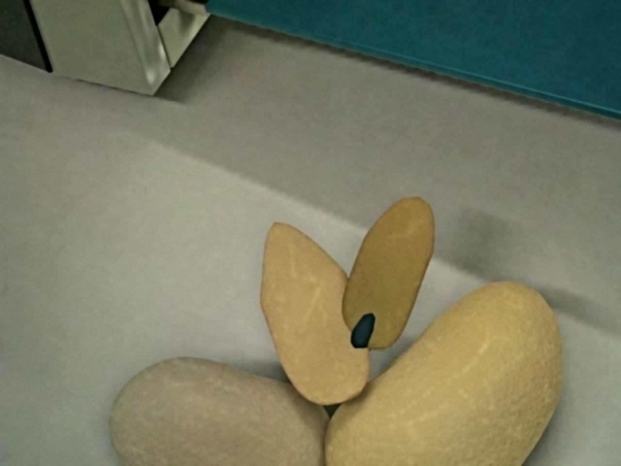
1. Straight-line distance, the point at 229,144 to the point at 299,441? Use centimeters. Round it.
12 centimetres
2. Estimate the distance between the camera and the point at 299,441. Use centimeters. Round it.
35 centimetres
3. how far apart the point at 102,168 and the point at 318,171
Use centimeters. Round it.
6 centimetres
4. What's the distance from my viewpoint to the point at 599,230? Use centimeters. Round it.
42 centimetres
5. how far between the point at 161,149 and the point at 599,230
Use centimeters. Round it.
13 centimetres
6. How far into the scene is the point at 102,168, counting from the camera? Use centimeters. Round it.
44 centimetres
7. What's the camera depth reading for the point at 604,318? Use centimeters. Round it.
40 centimetres
